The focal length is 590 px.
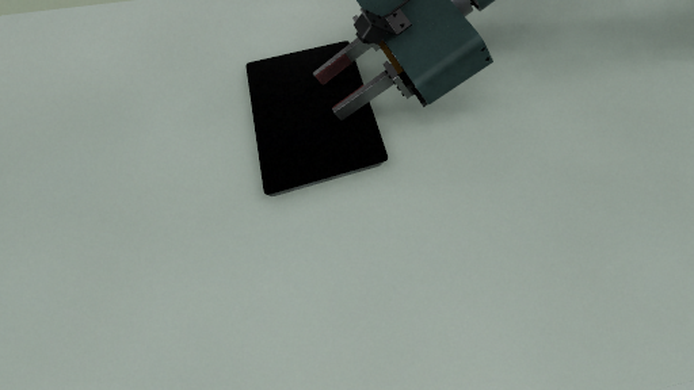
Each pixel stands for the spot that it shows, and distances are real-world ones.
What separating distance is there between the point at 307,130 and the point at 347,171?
0.227ft

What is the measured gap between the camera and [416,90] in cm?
57.6

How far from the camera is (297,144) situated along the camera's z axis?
0.605 m

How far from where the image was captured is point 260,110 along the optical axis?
2.076 feet

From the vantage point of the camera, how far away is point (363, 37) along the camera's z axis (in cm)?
56.1

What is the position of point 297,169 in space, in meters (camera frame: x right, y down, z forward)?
(-0.049, -0.025, 0.584)

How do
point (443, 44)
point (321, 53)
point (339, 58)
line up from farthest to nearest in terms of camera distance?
point (321, 53), point (339, 58), point (443, 44)

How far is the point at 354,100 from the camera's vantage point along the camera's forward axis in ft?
1.944

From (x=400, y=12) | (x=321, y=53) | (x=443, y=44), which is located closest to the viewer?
(x=443, y=44)

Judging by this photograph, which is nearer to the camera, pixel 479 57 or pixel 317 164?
pixel 479 57

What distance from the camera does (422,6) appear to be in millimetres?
575

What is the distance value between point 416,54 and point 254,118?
0.187 meters

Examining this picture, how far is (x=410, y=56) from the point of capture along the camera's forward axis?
559 millimetres

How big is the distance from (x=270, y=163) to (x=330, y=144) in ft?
0.214

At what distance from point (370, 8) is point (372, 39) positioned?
2.31 inches

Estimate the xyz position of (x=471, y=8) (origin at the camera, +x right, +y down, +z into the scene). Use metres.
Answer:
(0.122, -0.184, 0.577)

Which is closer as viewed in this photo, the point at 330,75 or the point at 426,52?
the point at 426,52

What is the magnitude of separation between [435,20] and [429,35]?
17 mm

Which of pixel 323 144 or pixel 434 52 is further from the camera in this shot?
pixel 323 144

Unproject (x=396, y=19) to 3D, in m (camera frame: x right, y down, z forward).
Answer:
(0.049, -0.174, 0.580)

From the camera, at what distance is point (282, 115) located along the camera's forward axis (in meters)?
0.629

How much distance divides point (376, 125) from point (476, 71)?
0.397 feet

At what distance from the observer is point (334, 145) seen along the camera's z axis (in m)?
0.605
